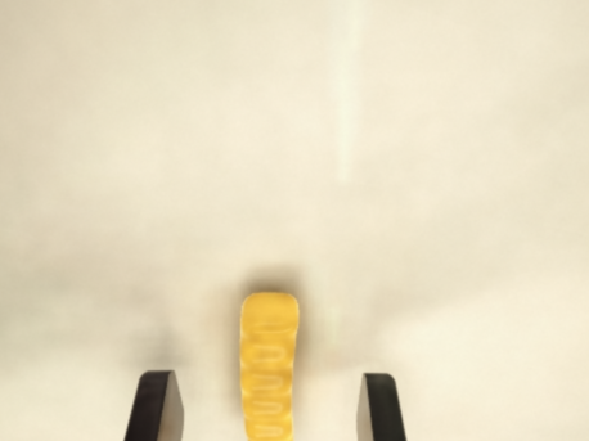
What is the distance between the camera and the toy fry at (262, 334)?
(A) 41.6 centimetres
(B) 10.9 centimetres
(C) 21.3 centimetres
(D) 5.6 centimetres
B
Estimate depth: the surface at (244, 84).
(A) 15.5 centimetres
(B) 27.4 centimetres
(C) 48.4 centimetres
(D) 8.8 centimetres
D
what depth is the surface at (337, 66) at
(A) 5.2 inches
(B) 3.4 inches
B
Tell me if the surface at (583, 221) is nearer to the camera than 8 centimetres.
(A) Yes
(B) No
B
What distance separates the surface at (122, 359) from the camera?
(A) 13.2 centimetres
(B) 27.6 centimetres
A
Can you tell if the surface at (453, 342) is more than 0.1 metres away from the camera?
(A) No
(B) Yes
B
